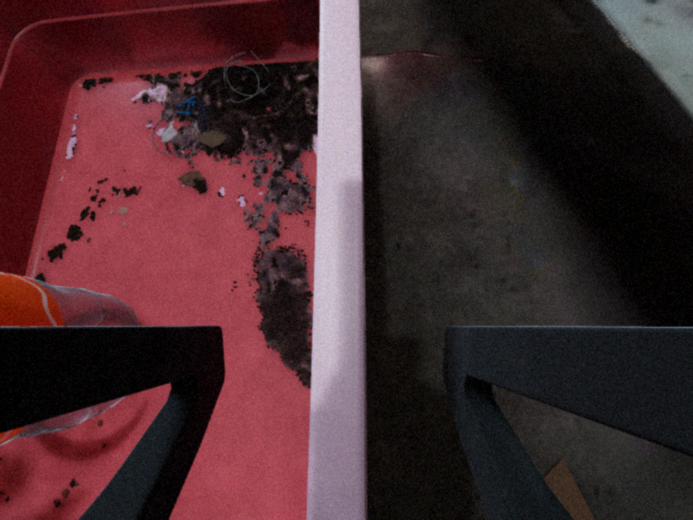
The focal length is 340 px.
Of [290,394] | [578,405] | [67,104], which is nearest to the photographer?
[578,405]

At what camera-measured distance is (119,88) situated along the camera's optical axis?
36.2 centimetres

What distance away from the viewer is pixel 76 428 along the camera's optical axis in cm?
27.6

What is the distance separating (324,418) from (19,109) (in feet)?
1.39

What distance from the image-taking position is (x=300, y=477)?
0.25 meters

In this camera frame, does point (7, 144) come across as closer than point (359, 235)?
No

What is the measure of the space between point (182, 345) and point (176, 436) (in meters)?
0.02

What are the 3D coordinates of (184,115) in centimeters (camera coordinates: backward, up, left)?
(-34.0, 14.7, 16.4)

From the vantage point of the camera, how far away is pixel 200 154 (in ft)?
1.09

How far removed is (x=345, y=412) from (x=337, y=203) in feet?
0.14

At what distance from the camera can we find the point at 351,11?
8.9cm

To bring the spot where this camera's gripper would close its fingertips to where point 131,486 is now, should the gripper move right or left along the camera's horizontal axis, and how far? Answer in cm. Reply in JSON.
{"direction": "left", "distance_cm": 3.2}

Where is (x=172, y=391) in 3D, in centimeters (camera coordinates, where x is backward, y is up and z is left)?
(-6.9, -2.7, 3.6)

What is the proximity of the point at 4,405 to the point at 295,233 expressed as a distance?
0.894 ft

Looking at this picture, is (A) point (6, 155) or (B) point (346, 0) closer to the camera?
(B) point (346, 0)

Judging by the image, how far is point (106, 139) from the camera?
34.6cm

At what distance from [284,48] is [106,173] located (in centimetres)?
21.8

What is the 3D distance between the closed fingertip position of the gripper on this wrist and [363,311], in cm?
2.0

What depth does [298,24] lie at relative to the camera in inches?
12.40

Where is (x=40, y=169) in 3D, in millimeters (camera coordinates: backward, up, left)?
(-330, 89, 300)

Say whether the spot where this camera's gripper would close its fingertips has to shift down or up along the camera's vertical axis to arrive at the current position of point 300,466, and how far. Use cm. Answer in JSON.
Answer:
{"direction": "down", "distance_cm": 13.3}

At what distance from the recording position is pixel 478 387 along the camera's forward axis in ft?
0.23

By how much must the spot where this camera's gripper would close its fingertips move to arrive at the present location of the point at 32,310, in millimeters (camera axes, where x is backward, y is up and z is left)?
(-105, -5, 173)

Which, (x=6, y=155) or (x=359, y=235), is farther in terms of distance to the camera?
(x=6, y=155)

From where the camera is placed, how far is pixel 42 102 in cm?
33.4

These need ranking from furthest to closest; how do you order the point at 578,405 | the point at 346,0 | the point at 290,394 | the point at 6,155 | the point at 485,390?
1. the point at 6,155
2. the point at 290,394
3. the point at 346,0
4. the point at 485,390
5. the point at 578,405

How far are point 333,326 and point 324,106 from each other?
0.05m
